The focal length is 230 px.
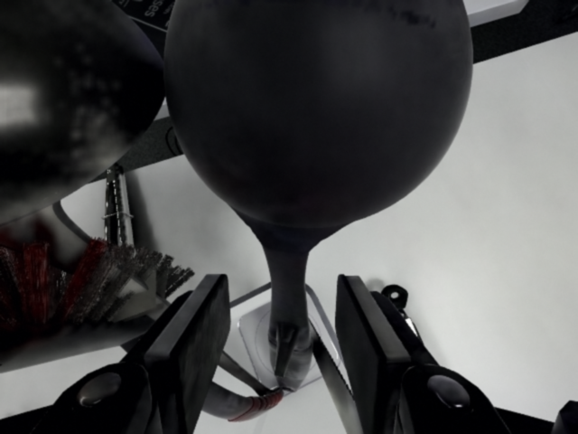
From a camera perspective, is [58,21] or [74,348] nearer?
[58,21]

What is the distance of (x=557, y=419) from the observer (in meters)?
0.03

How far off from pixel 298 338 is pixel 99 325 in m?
0.10

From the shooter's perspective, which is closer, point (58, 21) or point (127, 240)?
point (58, 21)

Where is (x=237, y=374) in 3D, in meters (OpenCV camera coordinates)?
(-0.036, 0.112, 0.167)

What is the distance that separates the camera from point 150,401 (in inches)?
1.46

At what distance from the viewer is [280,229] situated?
0.254 ft

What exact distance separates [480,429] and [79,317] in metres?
0.10

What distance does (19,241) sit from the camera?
0.06 meters

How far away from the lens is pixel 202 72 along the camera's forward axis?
0.169 ft

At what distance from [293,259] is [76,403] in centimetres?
6.3

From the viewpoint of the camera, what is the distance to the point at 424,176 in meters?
0.07

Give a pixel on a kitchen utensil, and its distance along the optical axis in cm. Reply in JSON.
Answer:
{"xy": [65, 316], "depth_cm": 7.1}

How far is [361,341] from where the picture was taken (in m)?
0.05

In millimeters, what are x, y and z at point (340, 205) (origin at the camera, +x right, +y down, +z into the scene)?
(14, -3, 63)

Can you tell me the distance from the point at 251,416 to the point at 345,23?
228mm

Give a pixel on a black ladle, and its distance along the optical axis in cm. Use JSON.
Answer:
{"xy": [362, 79], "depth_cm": 4.5}

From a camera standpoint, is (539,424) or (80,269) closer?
(539,424)

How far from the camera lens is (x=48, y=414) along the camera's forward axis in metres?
0.03
